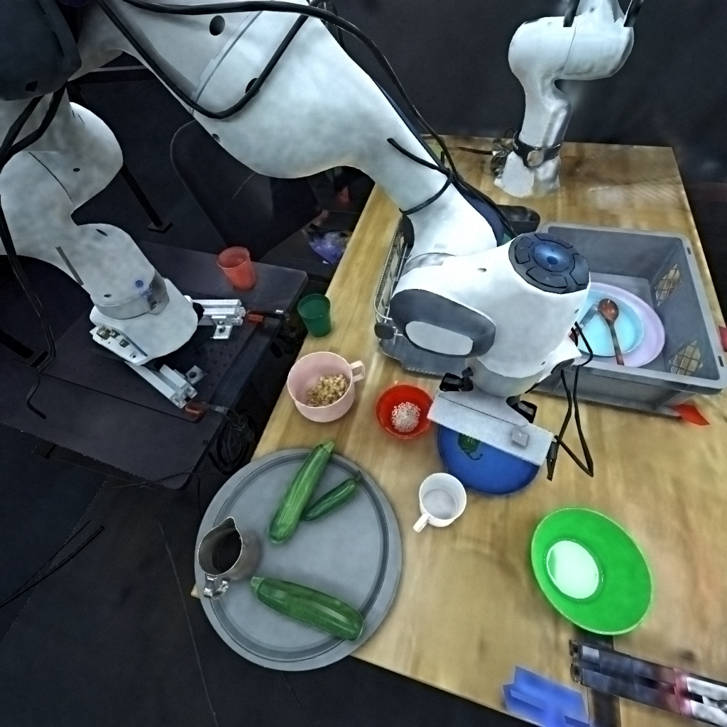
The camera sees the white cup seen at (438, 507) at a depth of 627mm.
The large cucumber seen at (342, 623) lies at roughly 514mm from the camera.
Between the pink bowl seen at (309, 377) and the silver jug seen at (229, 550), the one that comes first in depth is the silver jug.
